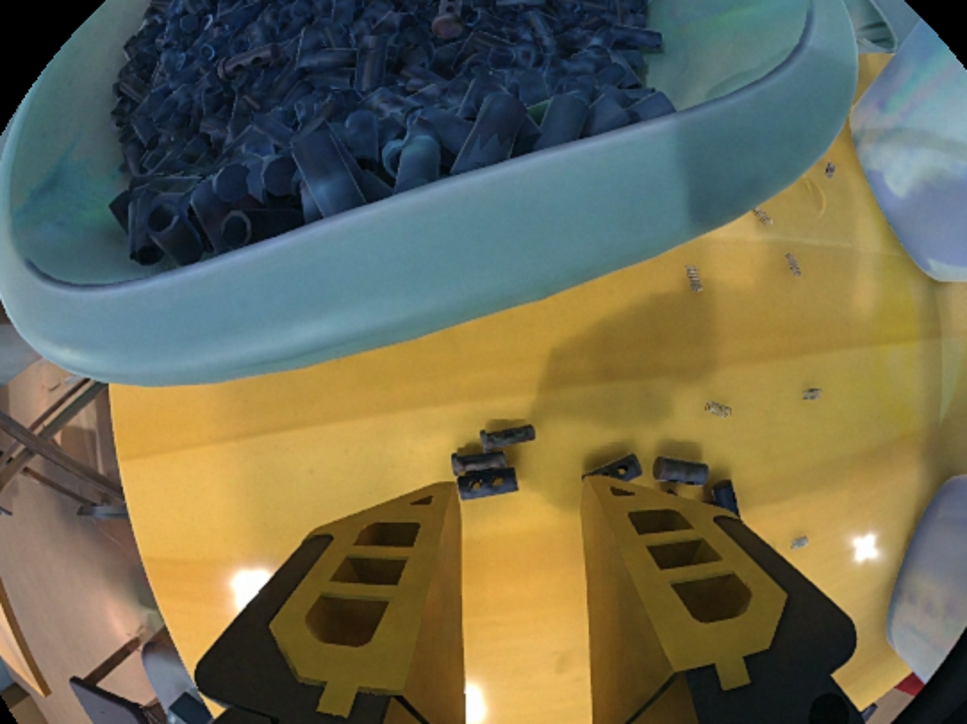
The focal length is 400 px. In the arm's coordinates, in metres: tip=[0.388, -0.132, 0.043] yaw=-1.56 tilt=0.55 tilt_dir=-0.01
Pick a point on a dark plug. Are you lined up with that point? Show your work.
Dark plug: pixel (443, 27)
Spot straight below the gripper: (515, 467)
Gap right in the picture ≈ -0.015 m
Gap up in the picture ≈ 0.107 m
Picture right, in the arm's axes = (cos(yaw), sin(yaw)) = (cos(-1.56), sin(-1.56)) = (0.011, -1.000)
Picture up, in the arm's axes = (-sin(yaw), cos(yaw)) = (1.000, 0.011)
Move = gap right * picture right + gap up * picture up = -0.015 * (0.011, -1.000) + 0.107 * (1.000, 0.011) = (0.107, 0.016) m
Goal = tip + move = (0.388, -0.132) + (0.107, 0.016) = (0.495, -0.116) m
Distance to move = sqrt(0.107^2 + 0.016^2) = 0.108 m
Lined up (within 0.02 m)? 0.108 >= 0.02, so no
